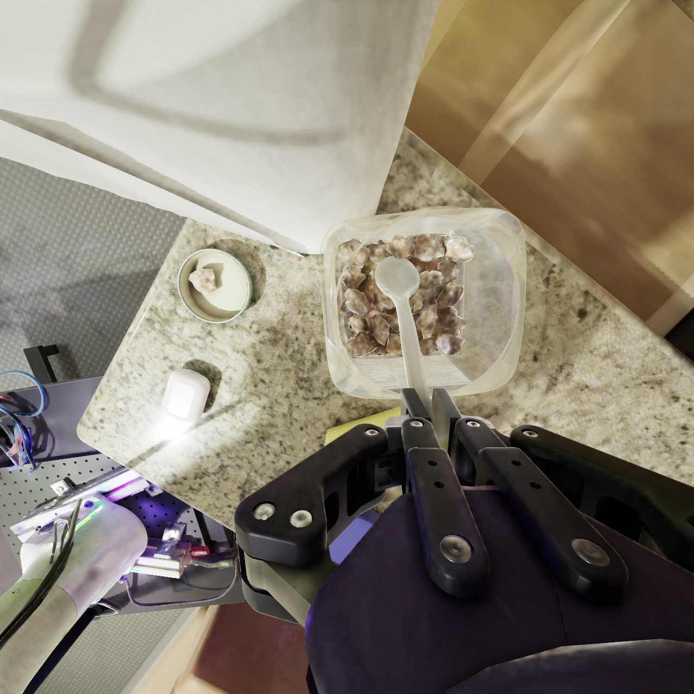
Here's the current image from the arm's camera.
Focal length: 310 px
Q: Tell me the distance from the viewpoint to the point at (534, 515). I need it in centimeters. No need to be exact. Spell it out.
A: Seven centimetres.
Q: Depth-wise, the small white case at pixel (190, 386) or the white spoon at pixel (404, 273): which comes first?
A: The white spoon.
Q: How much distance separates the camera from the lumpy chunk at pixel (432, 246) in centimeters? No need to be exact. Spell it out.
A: Twenty-five centimetres.
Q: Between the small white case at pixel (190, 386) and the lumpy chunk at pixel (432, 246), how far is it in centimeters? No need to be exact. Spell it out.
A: Twenty-eight centimetres.
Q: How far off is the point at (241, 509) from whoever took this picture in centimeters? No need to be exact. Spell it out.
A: Eight centimetres.
